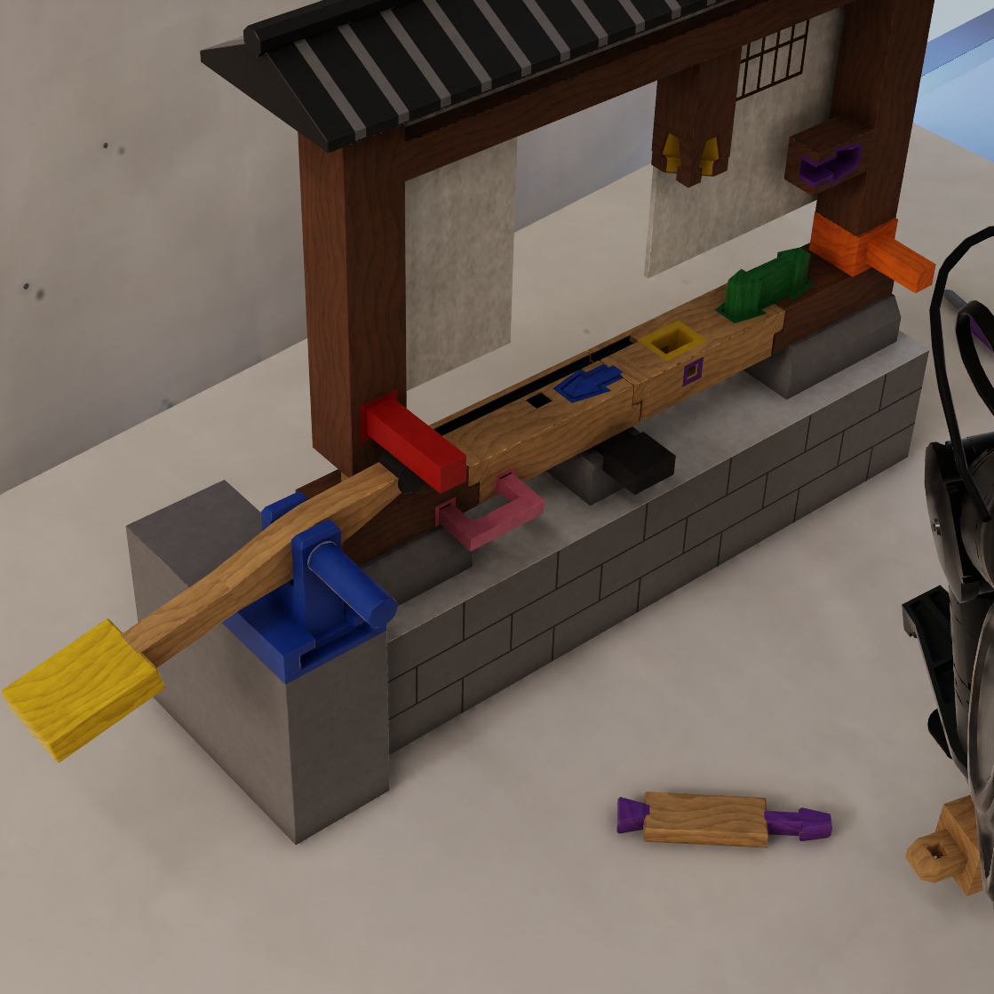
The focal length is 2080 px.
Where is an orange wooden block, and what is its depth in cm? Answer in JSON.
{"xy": [852, 262], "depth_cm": 107.9}
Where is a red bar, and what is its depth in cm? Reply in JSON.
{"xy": [398, 434], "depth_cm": 87.4}
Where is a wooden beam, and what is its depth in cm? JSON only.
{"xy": [685, 357], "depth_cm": 102.5}
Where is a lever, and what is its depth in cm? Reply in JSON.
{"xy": [74, 678], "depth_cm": 83.1}
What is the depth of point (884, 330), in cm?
112.3
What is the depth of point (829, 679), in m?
1.051
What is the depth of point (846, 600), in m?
1.096
